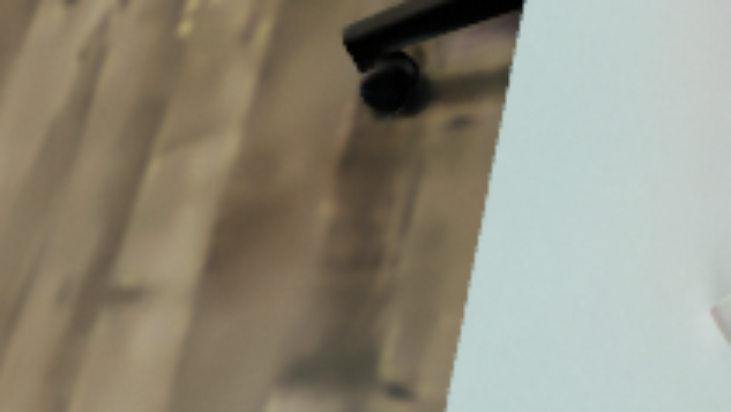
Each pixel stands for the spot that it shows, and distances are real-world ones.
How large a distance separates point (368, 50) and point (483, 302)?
3.930 ft

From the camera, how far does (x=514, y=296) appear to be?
1027 mm

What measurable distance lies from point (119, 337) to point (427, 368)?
324 mm

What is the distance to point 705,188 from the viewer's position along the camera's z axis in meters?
1.048

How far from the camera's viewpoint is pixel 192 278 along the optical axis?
2.148 metres

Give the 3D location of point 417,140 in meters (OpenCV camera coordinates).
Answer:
(0.054, -0.068, 2.215)

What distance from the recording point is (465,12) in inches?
85.64

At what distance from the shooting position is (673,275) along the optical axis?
1.015 meters

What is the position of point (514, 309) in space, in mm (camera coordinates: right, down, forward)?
(71, 50, 1021)

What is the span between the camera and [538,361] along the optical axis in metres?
0.996

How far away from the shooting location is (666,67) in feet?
3.645

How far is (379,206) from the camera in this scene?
2162mm

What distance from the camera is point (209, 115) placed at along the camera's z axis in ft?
7.575

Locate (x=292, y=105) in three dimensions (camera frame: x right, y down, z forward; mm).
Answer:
(-78, -107, 2292)
